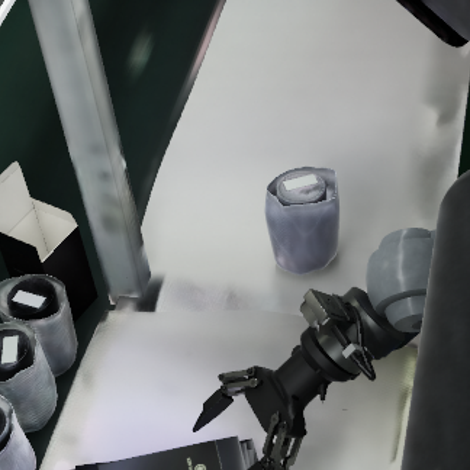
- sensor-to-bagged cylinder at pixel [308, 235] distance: 1.40 metres
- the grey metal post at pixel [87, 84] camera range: 1.24 metres
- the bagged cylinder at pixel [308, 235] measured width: 0.09 metres
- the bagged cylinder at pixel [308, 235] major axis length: 0.14 metres
